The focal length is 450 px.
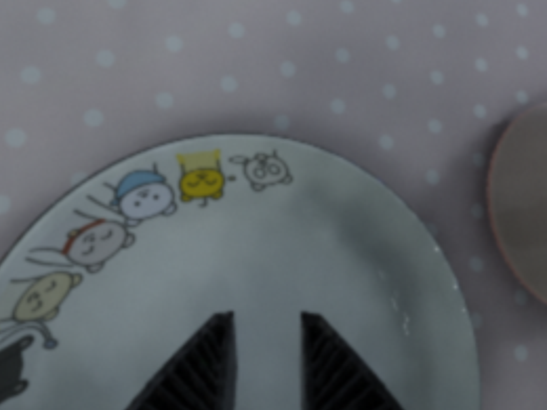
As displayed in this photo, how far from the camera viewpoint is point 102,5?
218 millimetres

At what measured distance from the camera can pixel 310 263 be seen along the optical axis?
0.217 m

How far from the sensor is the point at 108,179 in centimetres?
17.5

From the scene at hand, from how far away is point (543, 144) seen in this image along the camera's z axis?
0.747 ft

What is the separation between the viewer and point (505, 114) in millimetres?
275

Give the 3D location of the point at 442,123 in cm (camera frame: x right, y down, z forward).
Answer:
(10.1, -5.0, 26.3)

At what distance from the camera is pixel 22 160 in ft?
0.673

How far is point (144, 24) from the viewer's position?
22.3 cm

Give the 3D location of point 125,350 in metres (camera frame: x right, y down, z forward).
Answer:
(-0.062, 0.060, 0.194)

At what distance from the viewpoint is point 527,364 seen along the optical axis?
262mm

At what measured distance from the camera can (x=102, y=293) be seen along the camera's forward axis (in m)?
0.193

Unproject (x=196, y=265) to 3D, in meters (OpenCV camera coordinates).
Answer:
(-0.034, 0.026, 0.204)
